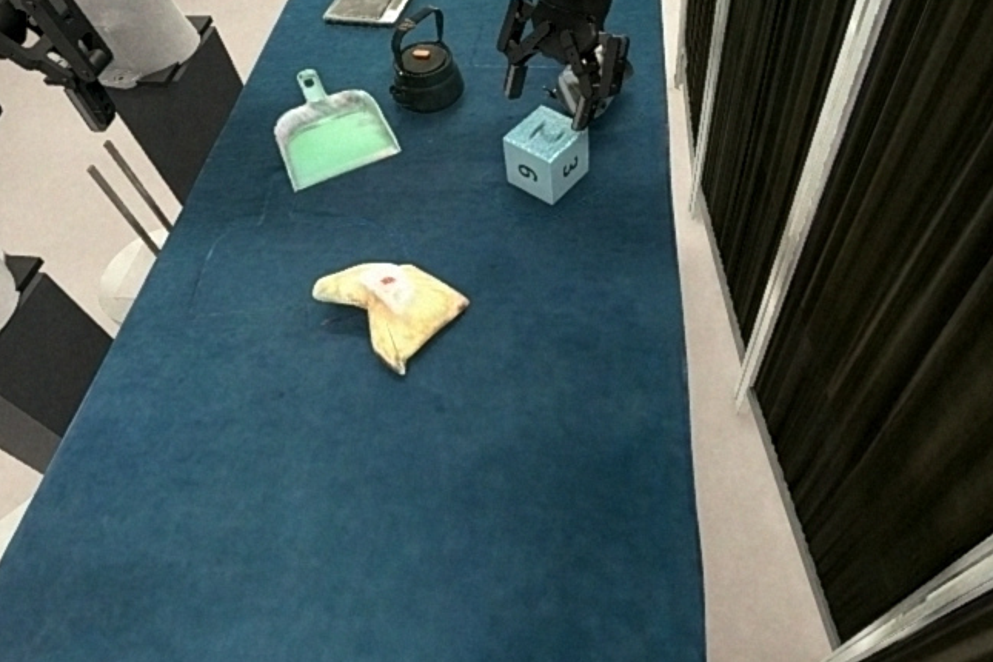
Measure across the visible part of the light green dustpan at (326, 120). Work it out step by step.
Real span ≈ 13.6 cm
Opposite edges: (277, 140), (375, 102)
Apparent span = sqrt((375 - 277)^2 + (140 - 102)^2) = 105 px
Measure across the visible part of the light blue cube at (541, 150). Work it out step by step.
Real span ≈ 10.5 cm
Opposite edges: (508, 132), (584, 173)
Apparent span = sqrt((584 - 508)^2 + (173 - 132)^2) = 86 px
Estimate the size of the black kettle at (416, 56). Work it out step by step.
Real span ≈ 11.8 cm
Opposite edges: (405, 20), (435, 112)
Apparent span = sqrt((435 - 405)^2 + (112 - 20)^2) = 97 px
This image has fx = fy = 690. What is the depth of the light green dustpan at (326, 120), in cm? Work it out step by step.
Distance = focal length * real span / apparent span = 690 * 13.6 / 105 = 89.4 cm
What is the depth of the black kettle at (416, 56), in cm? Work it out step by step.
Distance = focal length * real span / apparent span = 690 * 11.8 / 97 = 83.9 cm
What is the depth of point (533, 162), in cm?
76.7
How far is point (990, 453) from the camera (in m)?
0.626
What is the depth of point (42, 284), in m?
0.813
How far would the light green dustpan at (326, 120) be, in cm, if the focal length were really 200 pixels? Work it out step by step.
Distance = focal length * real span / apparent span = 200 * 13.6 / 105 = 25.9 cm
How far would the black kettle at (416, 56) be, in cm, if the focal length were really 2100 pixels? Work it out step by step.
Distance = focal length * real span / apparent span = 2100 * 11.8 / 97 = 255.5 cm
